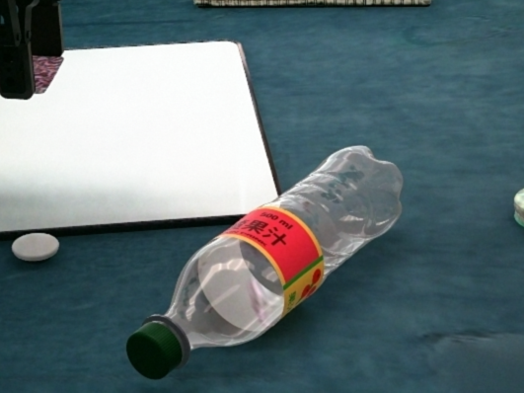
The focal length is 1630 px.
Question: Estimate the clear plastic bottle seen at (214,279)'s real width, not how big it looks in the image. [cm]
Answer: 6.1

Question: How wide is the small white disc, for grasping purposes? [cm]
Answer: 3.0

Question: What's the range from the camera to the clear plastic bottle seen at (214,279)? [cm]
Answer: 92.3

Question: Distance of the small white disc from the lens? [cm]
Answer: 103.7

